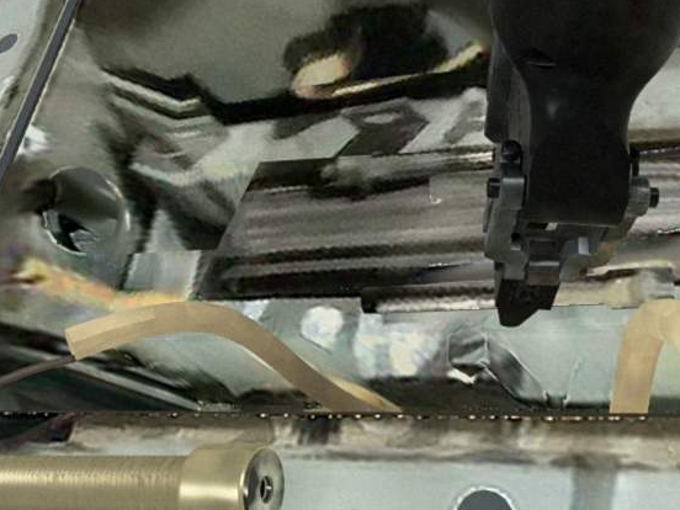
Give the depth of the brass stud located at (145, 484) relative to the camera. Measure in centimetres. Reply in plain English. Estimated at 18.7 centimetres.
Give the depth of the spot at pixel (64, 442) relative to the camera. Measure in centimetres. Reply in plain English. Estimated at 22.8 centimetres.
Give the depth of the spot at pixel (657, 322) relative to the camera. Measure in centimetres. Reply in plain English. Estimated at 16.1 centimetres.
Give the depth of the spot at pixel (9, 441) relative to the camera. Measure in centimetres. Reply in plain English. Estimated at 23.6 centimetres.
Give the depth of the spot at pixel (616, 386) relative to the camera. Measure in centimetres. Reply in plain English. Estimated at 20.3 centimetres.
Give the depth of the spot at pixel (500, 416) relative to the camera. Measure in centimetres. Reply in plain English. Estimated at 18.3 centimetres.
Please give distance of the brass stud located at (145, 484) from the spot at pixel (657, 322). Measure in centimetres. Reply in plain English. 13.6 centimetres or so.
Could you figure out which of the spot at pixel (667, 184) and the spot at pixel (548, 498) is farther away? Reply in plain English. The spot at pixel (667, 184) is more distant.
